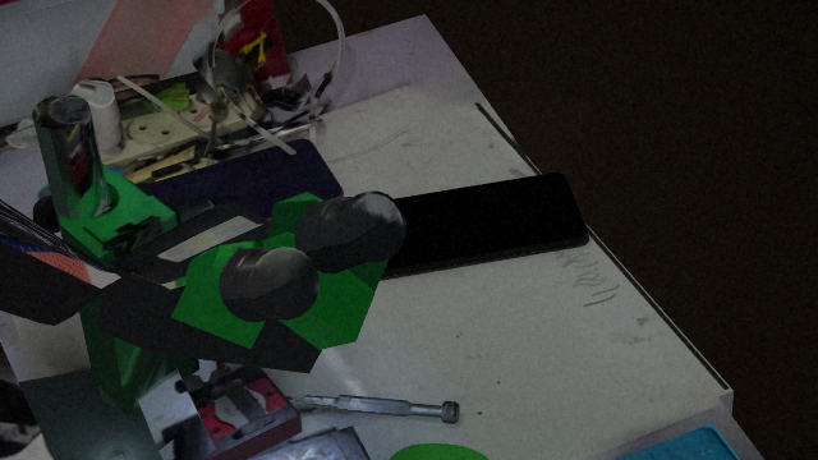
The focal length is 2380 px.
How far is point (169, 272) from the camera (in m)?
1.340
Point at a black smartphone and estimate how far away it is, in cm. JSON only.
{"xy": [481, 230], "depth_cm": 171.4}
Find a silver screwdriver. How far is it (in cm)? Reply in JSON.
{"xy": [428, 410], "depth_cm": 158.6}
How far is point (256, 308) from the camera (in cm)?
124.6
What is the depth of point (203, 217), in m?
1.411
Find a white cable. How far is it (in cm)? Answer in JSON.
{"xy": [341, 31], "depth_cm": 180.6}
